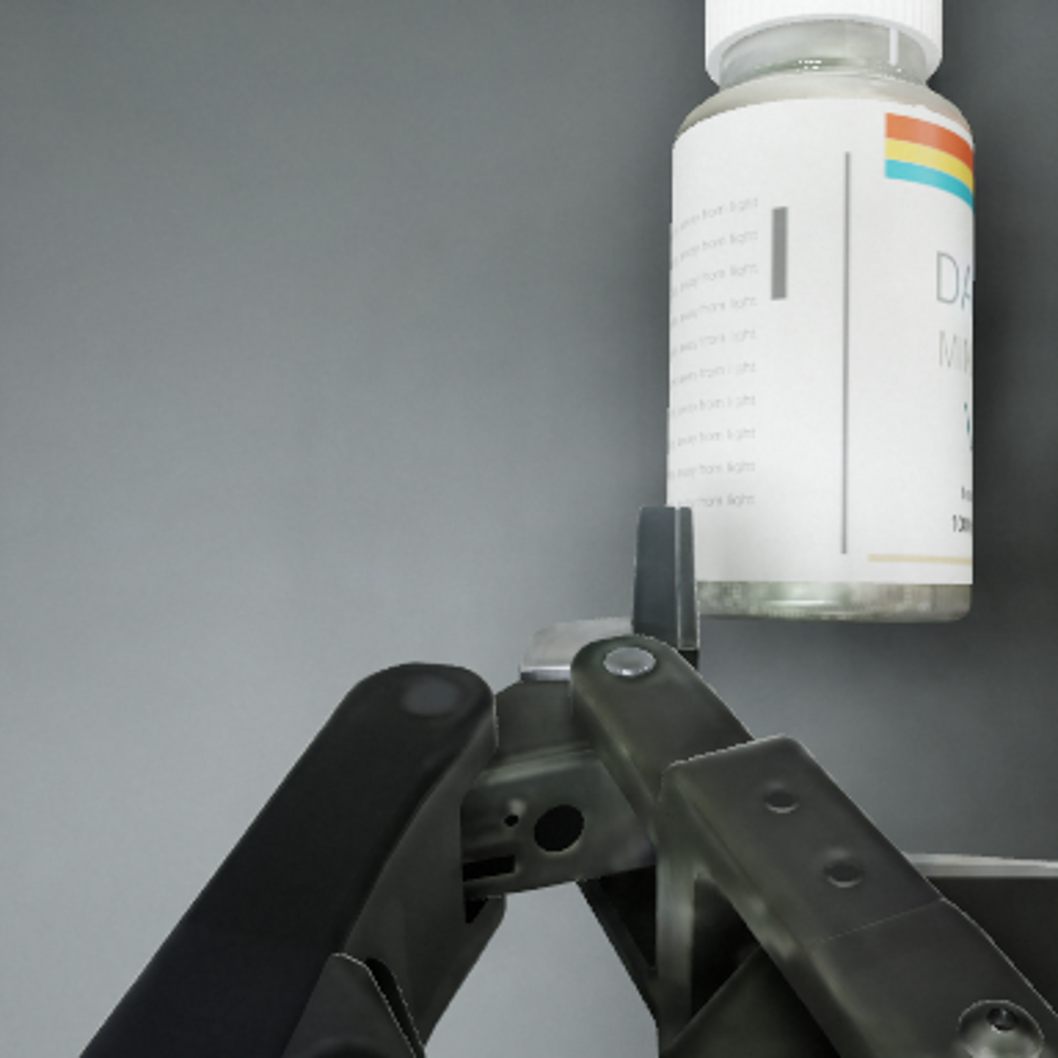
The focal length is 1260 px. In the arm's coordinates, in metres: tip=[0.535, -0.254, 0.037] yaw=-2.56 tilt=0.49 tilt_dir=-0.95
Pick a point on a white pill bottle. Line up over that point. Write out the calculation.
White pill bottle: at (786, 332)
Going straight down, the gripper lands at: (884, 561)
Gap right in the picture ≈ -0.016 m
Gap up in the picture ≈ 0.034 m
Picture right, in the arm's axes = (cos(yaw), sin(yaw)) = (cos(-2.56), sin(-2.56)) = (-0.836, -0.549)
Picture up, in the arm's axes = (-sin(yaw), cos(yaw)) = (0.549, -0.836)
Move = gap right × picture right + gap up × picture up = -0.016 × (-0.836, -0.549) + 0.034 × (0.549, -0.836) = (0.032, -0.020) m
New position = tip + move = (0.535, -0.254) + (0.032, -0.020) = (0.567, -0.274) m
Length of the move = √(0.032² + (-0.020)²) = 0.038 m
Lined up already (within 0.02 m)? 0.038 ≥ 0.02, so no
